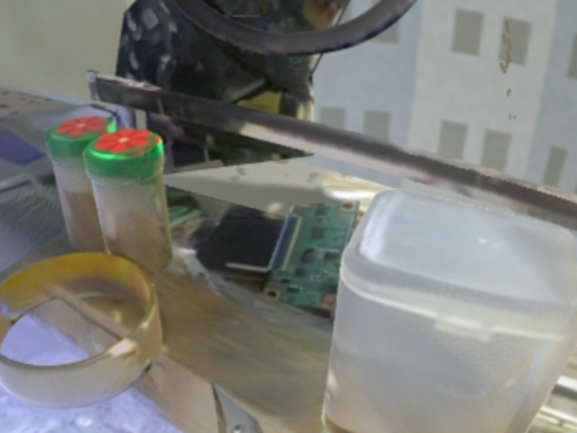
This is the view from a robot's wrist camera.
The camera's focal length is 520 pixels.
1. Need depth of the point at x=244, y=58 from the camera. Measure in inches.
Maybe 11.0 inches.
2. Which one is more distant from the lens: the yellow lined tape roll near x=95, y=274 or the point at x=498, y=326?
Looks like the yellow lined tape roll near x=95, y=274.
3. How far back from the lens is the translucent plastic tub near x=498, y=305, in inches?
5.4 inches from the camera.
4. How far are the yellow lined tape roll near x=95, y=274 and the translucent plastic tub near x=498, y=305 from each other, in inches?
I get 7.8 inches.
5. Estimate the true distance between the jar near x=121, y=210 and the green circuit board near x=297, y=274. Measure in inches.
Straight line: 3.6 inches.
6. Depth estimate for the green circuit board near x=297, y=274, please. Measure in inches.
Estimated at 10.2 inches.
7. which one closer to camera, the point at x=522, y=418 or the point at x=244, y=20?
The point at x=522, y=418 is nearer the lens.
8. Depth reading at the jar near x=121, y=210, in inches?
I'd estimate 9.4 inches.
